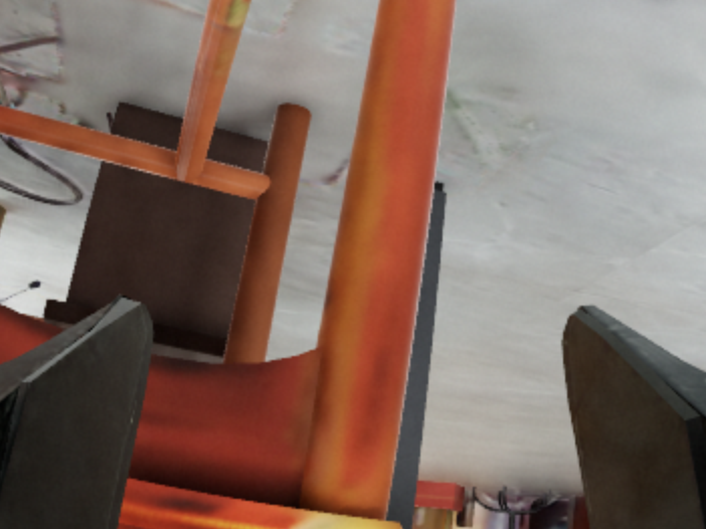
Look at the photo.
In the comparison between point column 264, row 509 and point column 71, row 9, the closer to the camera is point column 264, row 509.
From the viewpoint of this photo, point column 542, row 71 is 26.0in away.
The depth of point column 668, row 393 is 3.9in.
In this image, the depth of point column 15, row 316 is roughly 10.4in.
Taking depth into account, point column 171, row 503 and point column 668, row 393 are 7.5in apart.
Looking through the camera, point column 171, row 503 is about 9.7in away.
